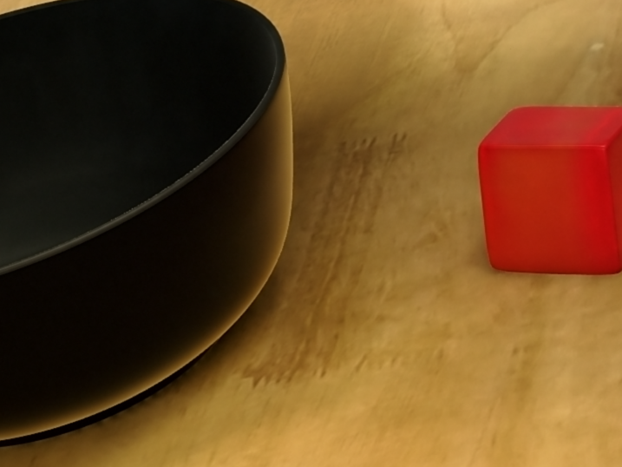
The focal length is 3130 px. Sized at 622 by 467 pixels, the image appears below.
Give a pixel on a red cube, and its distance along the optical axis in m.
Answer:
[553,174], 0.826 m

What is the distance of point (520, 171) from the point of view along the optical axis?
831 mm

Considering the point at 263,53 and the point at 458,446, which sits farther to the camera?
the point at 263,53

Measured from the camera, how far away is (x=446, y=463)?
76.8cm

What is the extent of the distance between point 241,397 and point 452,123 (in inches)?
5.69

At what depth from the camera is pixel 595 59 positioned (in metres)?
0.943

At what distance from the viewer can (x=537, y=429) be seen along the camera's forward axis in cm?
76.9

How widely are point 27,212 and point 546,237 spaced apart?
17.9cm

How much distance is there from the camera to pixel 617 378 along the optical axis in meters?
0.779

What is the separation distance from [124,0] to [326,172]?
7.9 cm

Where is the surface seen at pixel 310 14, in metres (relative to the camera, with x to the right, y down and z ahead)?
(0.000, -0.073, 1.038)

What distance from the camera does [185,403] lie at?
32.78 inches

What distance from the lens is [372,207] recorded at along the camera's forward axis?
90.1 centimetres

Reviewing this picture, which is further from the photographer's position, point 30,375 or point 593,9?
point 593,9

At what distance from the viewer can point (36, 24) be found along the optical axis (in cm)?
92.7

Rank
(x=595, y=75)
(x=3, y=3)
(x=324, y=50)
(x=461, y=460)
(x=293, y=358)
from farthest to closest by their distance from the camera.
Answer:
(x=3, y=3) → (x=324, y=50) → (x=595, y=75) → (x=293, y=358) → (x=461, y=460)

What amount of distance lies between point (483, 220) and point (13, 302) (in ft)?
0.506

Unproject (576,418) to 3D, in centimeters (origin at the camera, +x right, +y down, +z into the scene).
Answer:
(6.5, 4.5, 76.8)
